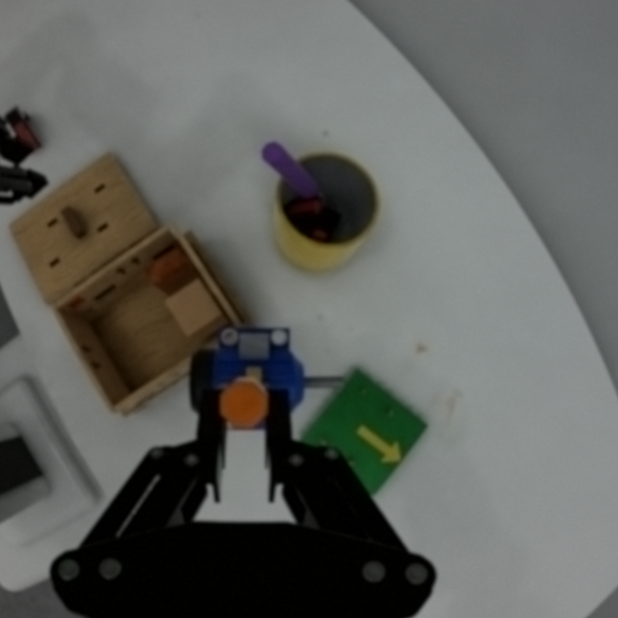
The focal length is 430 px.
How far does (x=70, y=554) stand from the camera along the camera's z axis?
78 mm

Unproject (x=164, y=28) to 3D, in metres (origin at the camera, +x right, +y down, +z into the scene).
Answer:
(-0.154, -0.318, 0.394)

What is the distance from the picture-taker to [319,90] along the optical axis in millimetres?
400

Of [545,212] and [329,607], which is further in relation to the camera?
[545,212]

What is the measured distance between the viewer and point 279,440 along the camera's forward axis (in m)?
0.121

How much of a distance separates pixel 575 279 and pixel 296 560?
43.0 centimetres

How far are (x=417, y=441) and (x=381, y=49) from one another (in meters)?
0.409

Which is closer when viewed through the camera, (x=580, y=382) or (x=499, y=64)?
(x=499, y=64)

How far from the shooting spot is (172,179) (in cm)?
37.1

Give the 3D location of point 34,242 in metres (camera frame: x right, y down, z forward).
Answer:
(-0.254, -0.062, 0.339)

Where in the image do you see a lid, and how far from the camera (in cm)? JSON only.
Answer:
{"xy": [86, 202], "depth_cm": 34.9}

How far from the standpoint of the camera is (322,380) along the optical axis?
0.800 feet

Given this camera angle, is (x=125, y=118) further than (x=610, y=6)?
Yes

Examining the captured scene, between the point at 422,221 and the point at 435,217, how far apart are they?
0.015 meters

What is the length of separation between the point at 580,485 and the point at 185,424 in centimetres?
41.5

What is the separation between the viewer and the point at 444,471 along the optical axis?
1.198 ft

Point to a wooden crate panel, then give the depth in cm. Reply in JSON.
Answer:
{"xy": [83, 333], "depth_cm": 29.1}

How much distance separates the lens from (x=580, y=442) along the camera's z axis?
1.263 ft

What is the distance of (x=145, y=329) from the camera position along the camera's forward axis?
13.14 inches
